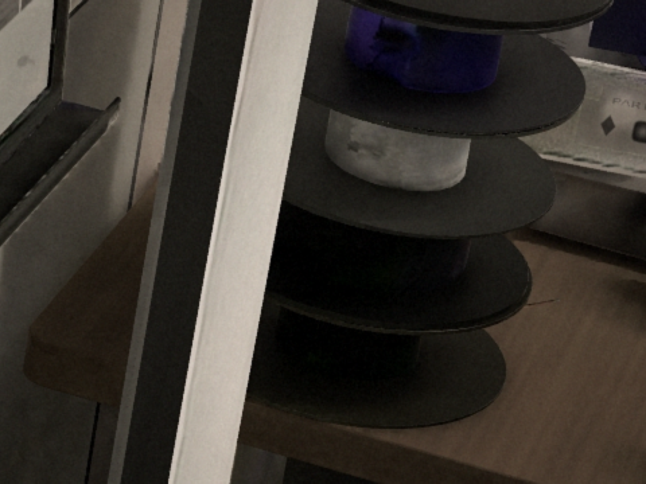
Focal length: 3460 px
Which is at less depth: the spot at pixel (x=140, y=139) or the filament spool at pixel (x=439, y=81)? -> filament spool at pixel (x=439, y=81)
How far does the camera sit from the spot at pixel (x=294, y=249), in metres? Just the number. -> 2.1
What's the camera depth reading for the spot at pixel (x=316, y=152), in metres? Just the number. -> 2.1
